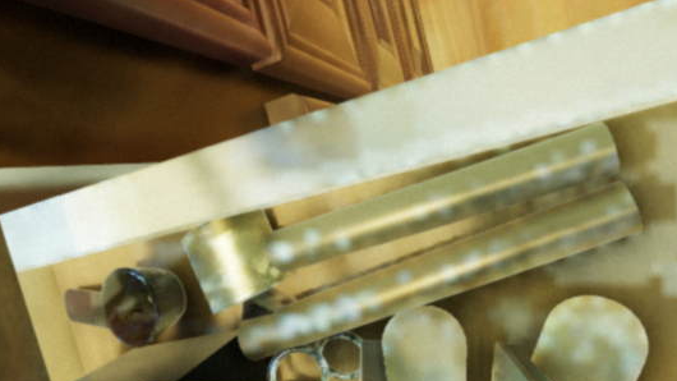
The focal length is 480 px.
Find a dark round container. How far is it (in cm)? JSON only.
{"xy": [134, 322], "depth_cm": 20.7}
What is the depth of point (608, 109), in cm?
8.7
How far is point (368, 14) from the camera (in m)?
0.406
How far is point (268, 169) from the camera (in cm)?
11.1
